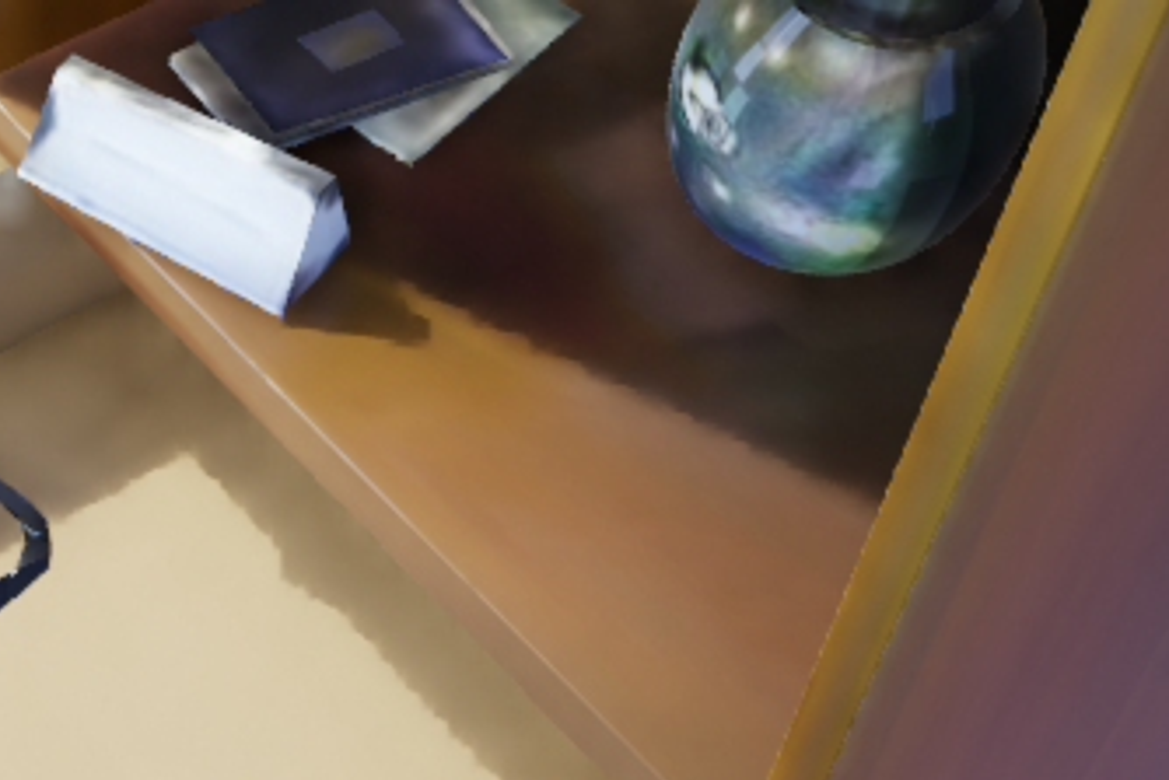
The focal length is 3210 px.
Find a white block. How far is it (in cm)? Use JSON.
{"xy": [103, 138], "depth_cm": 92.9}
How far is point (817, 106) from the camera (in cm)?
87.6
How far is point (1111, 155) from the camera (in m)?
0.608
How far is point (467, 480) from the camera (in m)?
0.892
